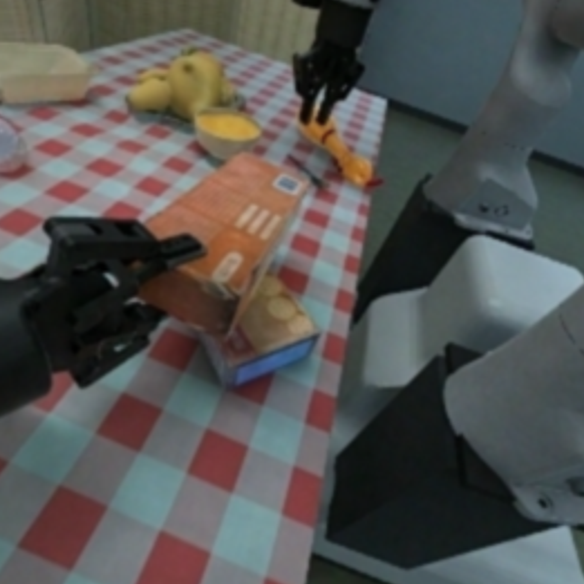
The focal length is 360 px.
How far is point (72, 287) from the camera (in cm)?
20.0
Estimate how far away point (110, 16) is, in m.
1.23
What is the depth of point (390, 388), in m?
0.62
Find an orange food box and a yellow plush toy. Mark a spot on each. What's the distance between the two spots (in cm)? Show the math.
Orange food box: at (229, 224), depth ≈ 30.7 cm
Yellow plush toy: at (202, 79), depth ≈ 66.2 cm
Gap across the image ≈ 35.1 cm
Depth gap = 66.2 − 30.7 = 35.5 cm
Total distance = √(gap across the image² + depth gap²) = √(35.1² + 35.5²) = 49.9 cm
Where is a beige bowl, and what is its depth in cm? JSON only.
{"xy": [218, 146], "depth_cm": 59.4}
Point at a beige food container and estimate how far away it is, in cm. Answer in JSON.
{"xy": [10, 77], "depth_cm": 56.3}
